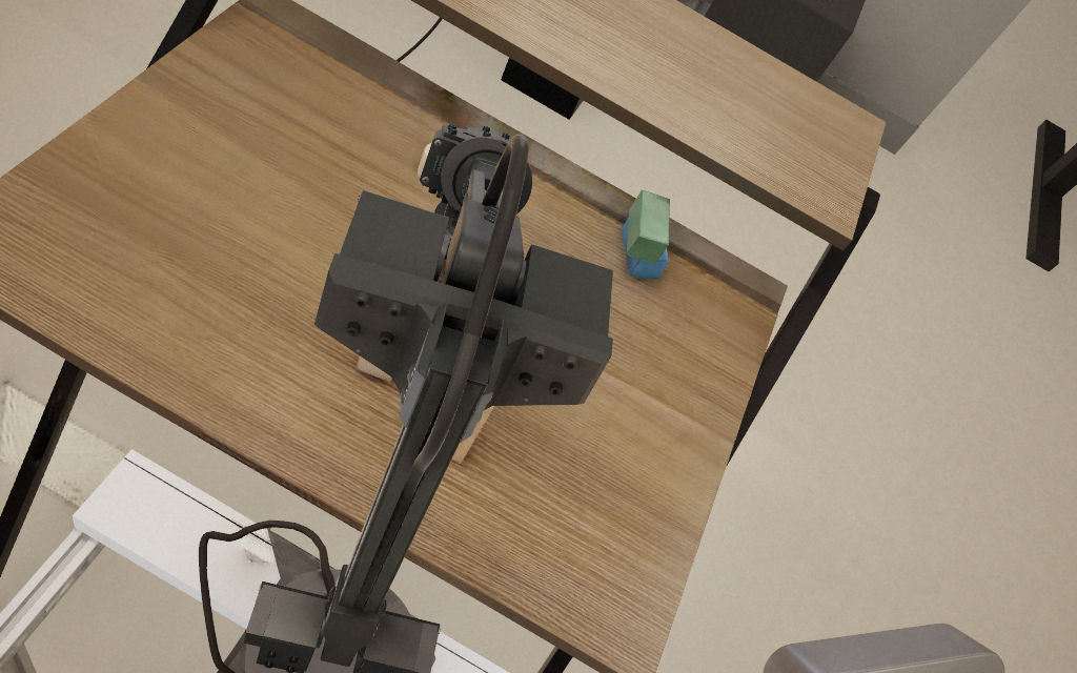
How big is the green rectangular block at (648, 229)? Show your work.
True span ≈ 6.8 cm
Edges: (646, 261), (651, 192)
Span in pixels = sqrt((651 - 646)^2 + (261 - 192)^2) = 69 px
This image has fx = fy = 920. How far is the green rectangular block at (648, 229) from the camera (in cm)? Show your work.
Distance = focal length * true span / span in pixels = 920 * 6.8 / 69 = 90.7 cm
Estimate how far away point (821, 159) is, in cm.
86.9
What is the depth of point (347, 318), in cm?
32.7
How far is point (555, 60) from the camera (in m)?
0.821
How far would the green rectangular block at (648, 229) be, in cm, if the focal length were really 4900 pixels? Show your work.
Distance = focal length * true span / span in pixels = 4900 * 6.8 / 69 = 482.9 cm
